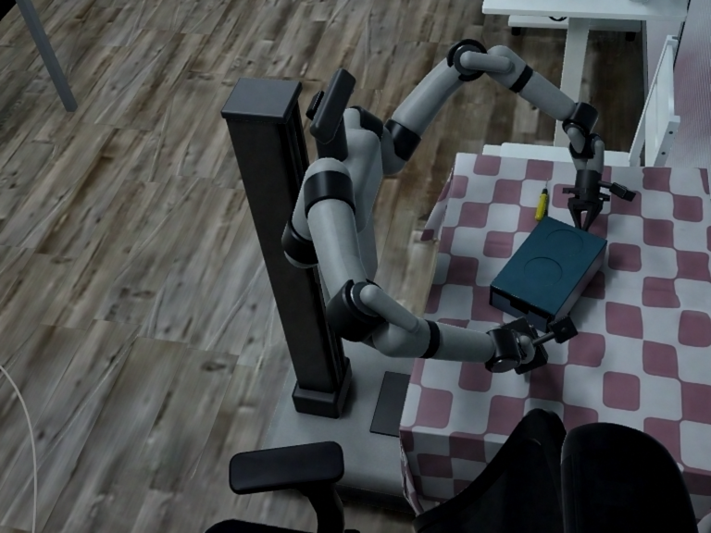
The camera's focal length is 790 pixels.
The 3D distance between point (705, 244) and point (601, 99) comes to 6 ft.
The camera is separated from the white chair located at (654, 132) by 7 ft.
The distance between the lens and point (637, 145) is 8 ft.
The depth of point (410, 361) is 7 ft.
